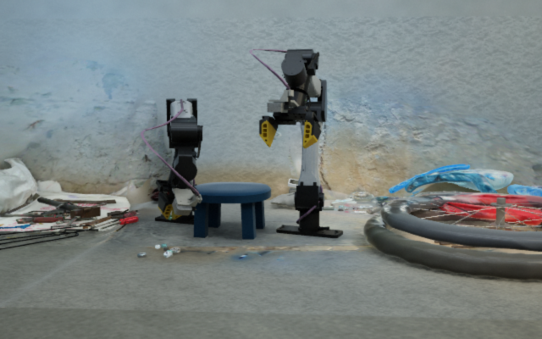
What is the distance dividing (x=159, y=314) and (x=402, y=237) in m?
0.67

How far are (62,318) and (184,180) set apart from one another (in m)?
0.45

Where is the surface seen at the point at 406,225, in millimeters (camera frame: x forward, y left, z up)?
(1428, -353, -145)

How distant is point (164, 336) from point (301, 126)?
0.88 metres

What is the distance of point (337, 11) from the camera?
86.59 inches

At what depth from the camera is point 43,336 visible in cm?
93.1

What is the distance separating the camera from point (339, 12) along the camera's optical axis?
2.20m

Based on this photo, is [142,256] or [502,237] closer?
[502,237]

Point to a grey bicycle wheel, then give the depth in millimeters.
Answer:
(458, 236), 1305 millimeters

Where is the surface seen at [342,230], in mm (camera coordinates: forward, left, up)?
(1669, -219, -188)

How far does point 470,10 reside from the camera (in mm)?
2200

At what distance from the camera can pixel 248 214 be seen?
1.60 metres

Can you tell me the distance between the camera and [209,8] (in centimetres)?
219.7

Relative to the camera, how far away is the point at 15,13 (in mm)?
2199

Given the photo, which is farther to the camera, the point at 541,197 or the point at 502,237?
the point at 541,197

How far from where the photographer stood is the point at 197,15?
220.1cm

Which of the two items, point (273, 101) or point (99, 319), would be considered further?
point (273, 101)

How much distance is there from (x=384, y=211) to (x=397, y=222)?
128 millimetres

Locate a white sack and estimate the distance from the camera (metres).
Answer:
(21, 185), 2.164 metres
